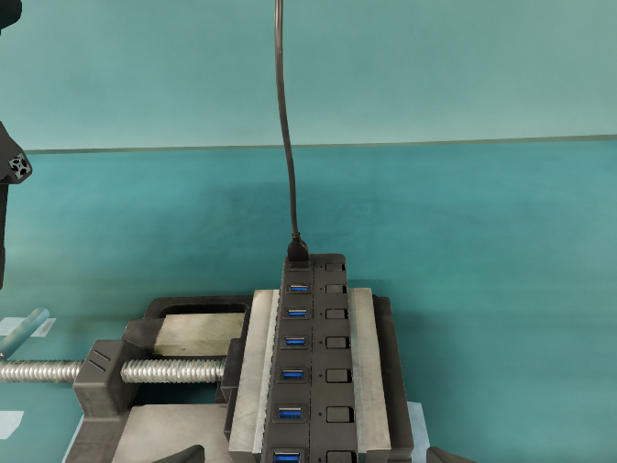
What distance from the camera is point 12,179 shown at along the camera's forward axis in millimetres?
192

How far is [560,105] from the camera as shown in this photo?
1.546ft

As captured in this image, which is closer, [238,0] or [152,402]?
[152,402]

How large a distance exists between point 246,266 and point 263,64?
0.874ft

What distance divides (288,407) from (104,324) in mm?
198

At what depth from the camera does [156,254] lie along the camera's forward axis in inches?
14.53

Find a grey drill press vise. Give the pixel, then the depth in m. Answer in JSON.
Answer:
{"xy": [99, 439], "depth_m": 0.216}

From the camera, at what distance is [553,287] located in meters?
0.310

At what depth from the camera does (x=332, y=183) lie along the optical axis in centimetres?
44.5

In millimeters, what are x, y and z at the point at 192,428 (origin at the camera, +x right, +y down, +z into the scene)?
(-66, 113, 213)

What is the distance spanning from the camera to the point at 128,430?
21.5 cm

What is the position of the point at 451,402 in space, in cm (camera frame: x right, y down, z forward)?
(9.6, 11.5, 24.4)

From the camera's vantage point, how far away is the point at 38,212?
0.434 meters

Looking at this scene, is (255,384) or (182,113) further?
(182,113)

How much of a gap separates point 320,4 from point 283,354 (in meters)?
0.387

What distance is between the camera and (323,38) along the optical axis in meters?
0.439

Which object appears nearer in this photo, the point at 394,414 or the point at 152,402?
the point at 394,414

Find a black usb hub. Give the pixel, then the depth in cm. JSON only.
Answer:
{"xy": [306, 364], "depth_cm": 21.0}

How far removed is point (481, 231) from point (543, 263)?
0.061 m

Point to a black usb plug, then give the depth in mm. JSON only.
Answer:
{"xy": [295, 256], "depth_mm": 255}
